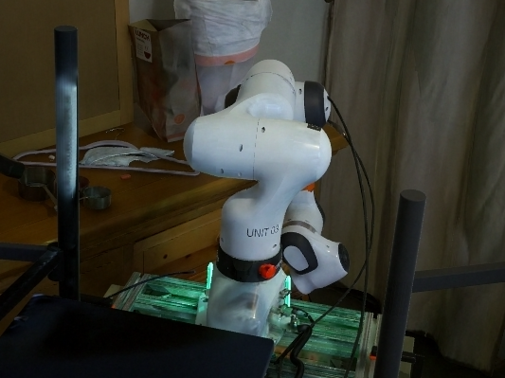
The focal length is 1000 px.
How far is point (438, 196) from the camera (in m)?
2.993
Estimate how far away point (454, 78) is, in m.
2.830
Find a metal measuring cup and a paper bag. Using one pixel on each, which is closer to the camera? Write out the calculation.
Metal measuring cup: pixel (93, 204), depth ≈ 211.1 cm
Paper bag: pixel (167, 40), depth ≈ 236.9 cm
Comparison: 211.1 < 236.9
Closer: metal measuring cup
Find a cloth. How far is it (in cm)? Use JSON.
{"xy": [102, 153], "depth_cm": 232.3}
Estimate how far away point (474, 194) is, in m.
2.858
